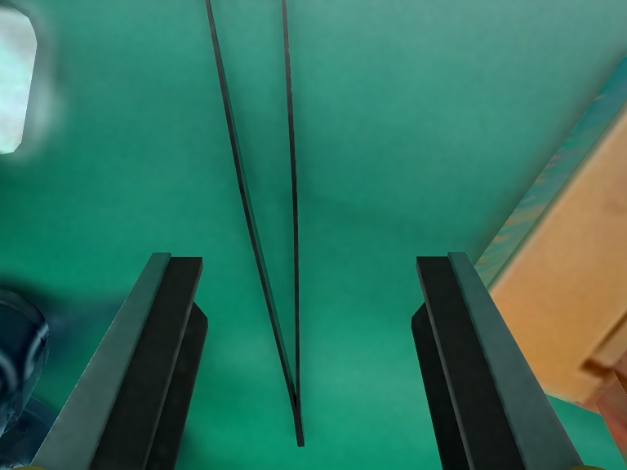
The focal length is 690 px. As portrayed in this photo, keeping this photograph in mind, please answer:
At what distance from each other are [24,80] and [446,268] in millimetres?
131

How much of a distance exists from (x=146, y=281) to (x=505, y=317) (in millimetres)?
129

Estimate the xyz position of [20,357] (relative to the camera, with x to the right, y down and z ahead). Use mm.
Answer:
(-96, 40, 226)

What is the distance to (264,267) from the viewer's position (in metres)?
0.234

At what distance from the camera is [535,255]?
217 millimetres

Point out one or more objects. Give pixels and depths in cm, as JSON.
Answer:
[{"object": "black tweezers", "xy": [298, 419], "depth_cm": 26.6}]

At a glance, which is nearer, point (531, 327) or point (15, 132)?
point (15, 132)

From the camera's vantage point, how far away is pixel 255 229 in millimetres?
226

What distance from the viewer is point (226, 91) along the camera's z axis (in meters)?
0.200

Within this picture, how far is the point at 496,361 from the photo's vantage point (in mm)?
125

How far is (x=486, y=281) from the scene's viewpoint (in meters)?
0.225

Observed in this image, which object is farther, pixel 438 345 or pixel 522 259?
pixel 522 259

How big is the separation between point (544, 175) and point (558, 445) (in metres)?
0.125

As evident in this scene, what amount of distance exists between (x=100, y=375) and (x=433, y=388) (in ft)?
0.220

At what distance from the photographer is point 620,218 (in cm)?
21.0

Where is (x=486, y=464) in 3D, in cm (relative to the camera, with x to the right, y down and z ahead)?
(2.6, 3.5, 10.4)

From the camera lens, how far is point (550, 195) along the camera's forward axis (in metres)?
0.209

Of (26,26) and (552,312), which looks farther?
(552,312)
